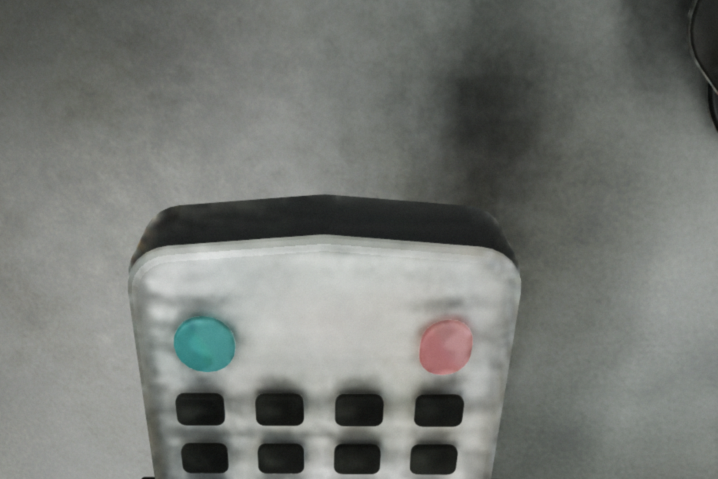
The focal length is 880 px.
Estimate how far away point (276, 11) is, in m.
0.226
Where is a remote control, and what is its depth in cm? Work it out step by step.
Location: (298, 374)
Endpoints: (153, 468), (492, 468)
Size in pixels = 492 − 153 = 339 px
True size ≈ 4.7 cm
Depth = focal length × true size / size in pixels = 880 × 4.7 / 339 = 12.2 cm
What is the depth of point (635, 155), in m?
0.221
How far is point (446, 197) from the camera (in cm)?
23.6
